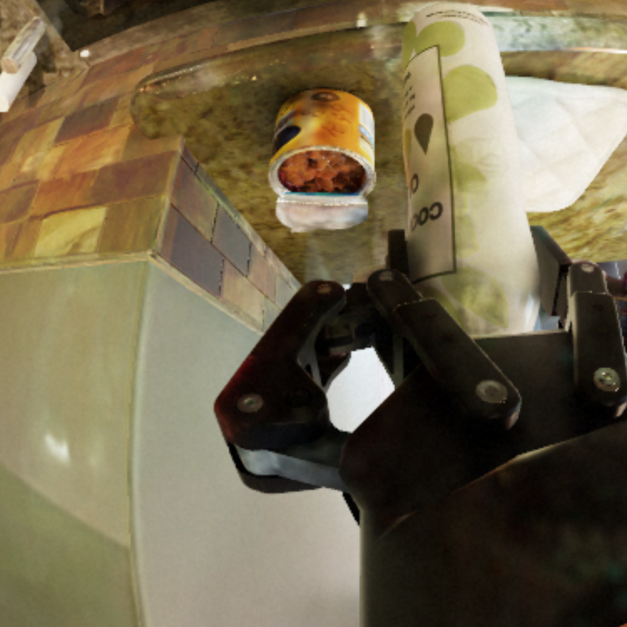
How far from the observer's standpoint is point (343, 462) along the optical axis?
0.08 metres

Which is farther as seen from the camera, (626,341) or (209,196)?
(209,196)

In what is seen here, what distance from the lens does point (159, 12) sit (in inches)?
14.59

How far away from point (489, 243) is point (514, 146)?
5.3 cm

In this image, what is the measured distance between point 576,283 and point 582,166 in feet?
1.06

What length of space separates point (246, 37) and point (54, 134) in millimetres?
265

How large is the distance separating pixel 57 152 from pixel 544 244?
1.621ft

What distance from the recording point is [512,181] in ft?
0.45

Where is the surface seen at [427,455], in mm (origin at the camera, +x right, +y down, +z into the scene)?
(19, 26, 71)

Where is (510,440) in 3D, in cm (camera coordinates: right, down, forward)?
(3.5, 2.5, 6.9)

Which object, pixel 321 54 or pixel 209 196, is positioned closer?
pixel 321 54

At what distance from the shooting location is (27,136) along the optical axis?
0.44m

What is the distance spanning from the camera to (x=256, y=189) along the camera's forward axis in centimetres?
43.9

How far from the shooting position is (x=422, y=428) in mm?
77

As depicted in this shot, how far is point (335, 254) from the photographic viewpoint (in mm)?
600

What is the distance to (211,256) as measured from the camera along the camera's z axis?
42.3 cm
